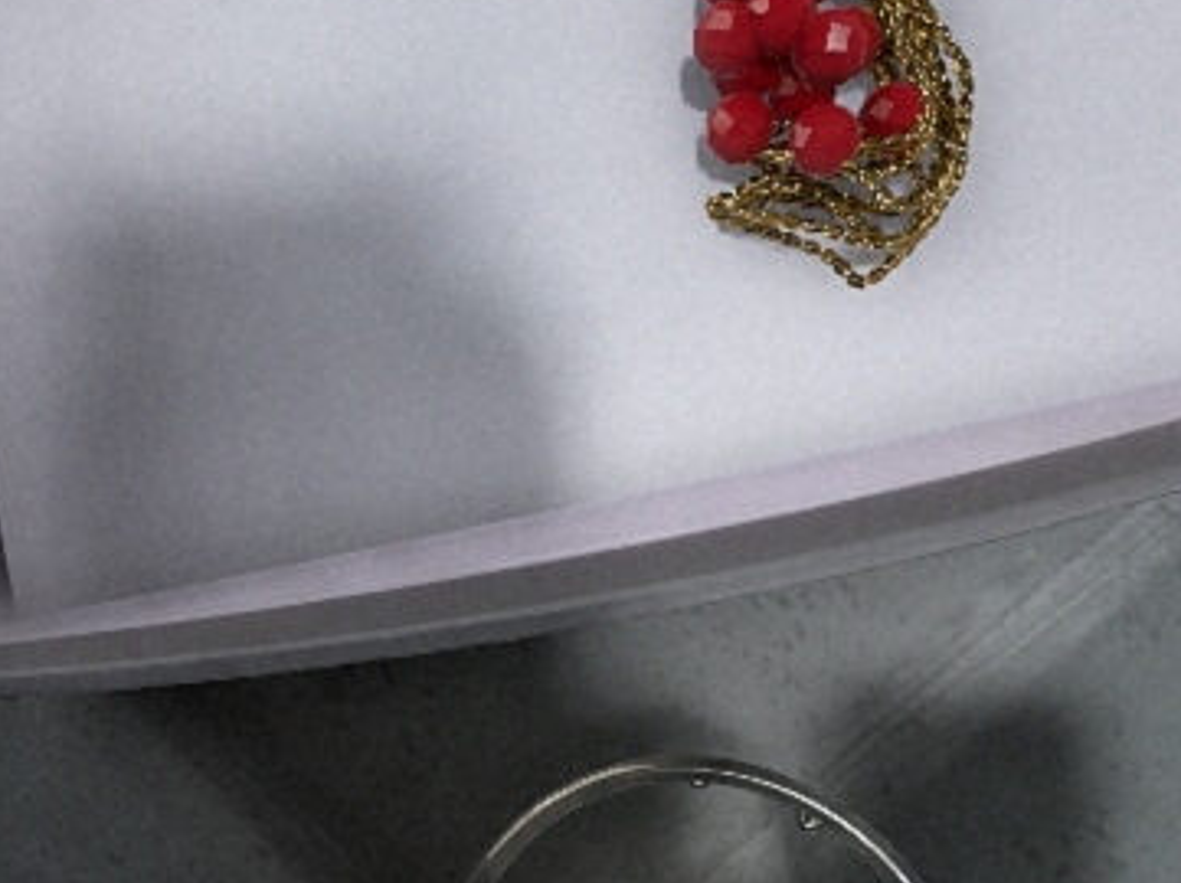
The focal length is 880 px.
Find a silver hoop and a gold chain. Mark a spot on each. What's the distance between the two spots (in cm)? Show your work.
Silver hoop: pixel (708, 773), depth: about 8.3 cm
Gold chain: pixel (737, 24), depth: about 10.8 cm
Offset in the image plane: about 8.4 cm
Depth offset = 10.8 - 8.3 = 2.5 cm
Distance = sqrt(offset in the image plane^2 + depth offset^2) = sqrt(8.4^2 + 2.5^2) = 8.8 cm
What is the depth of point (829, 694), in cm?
12.5
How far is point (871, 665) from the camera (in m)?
0.125
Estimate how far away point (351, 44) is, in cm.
12.2
